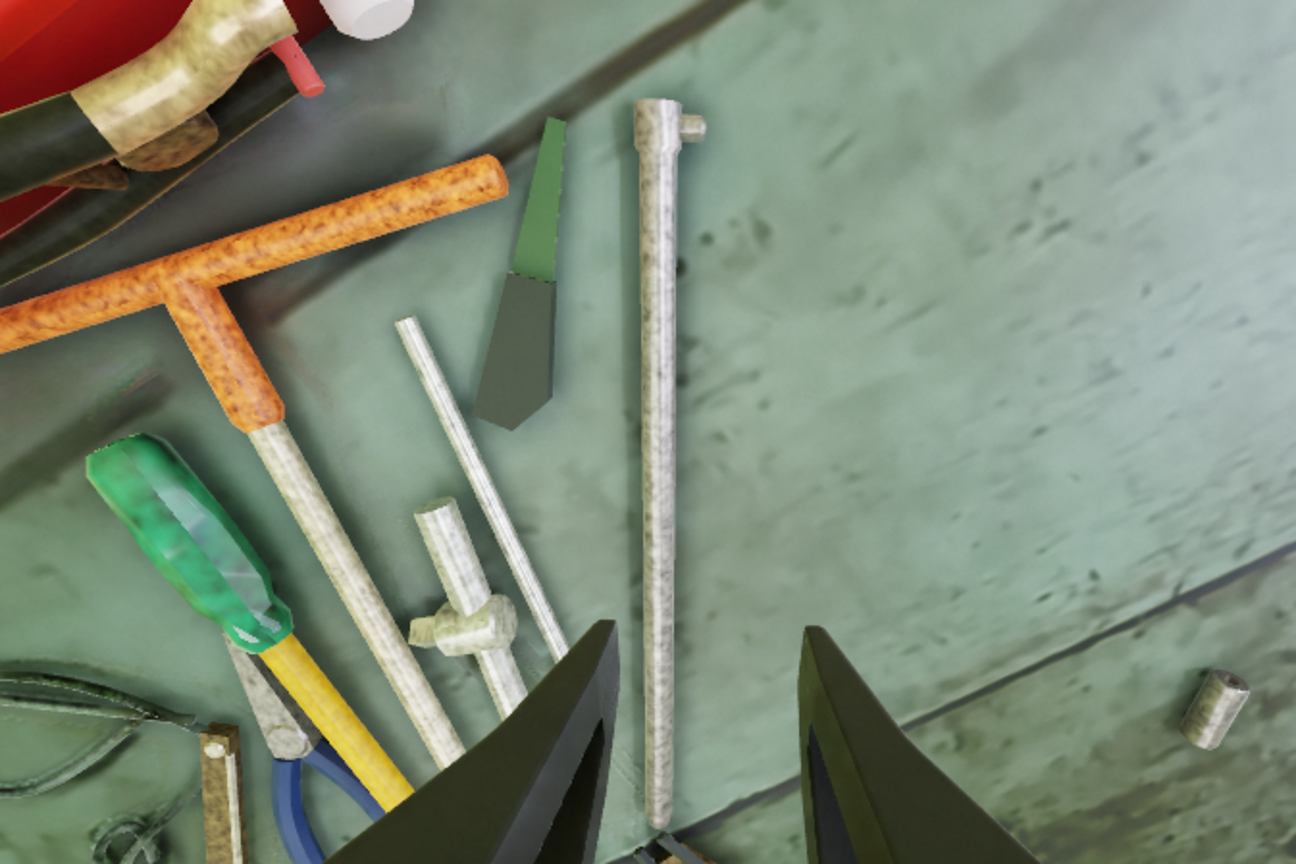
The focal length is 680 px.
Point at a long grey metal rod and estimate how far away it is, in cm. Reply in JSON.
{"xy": [663, 143], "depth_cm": 18.5}
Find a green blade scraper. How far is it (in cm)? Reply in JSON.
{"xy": [518, 358], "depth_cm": 20.8}
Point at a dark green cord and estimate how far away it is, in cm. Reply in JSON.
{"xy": [151, 712], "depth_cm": 24.8}
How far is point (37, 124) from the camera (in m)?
0.14
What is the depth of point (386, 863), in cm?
5.5
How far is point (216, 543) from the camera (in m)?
0.22
